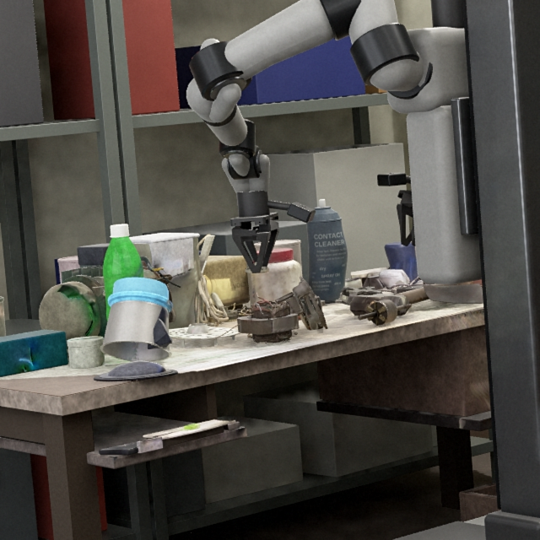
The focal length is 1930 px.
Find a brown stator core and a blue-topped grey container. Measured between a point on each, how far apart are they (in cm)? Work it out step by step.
Brown stator core: at (273, 329), depth ~ 326.0 cm
Blue-topped grey container: at (137, 310), depth ~ 308.9 cm
Offset across the image ~ 22.3 cm
Depth offset = 326.0 - 308.9 = 17.1 cm
Straight-line distance = sqrt(offset across the image**2 + depth offset**2) = sqrt(22.3**2 + 17.1**2) = 28.1 cm
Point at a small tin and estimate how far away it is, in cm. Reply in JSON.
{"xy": [87, 347], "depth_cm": 315.1}
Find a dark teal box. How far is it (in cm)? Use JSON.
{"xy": [29, 358], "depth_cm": 316.2}
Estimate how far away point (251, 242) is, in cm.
349.9
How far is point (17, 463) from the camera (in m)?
3.818
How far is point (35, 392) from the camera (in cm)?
295.1
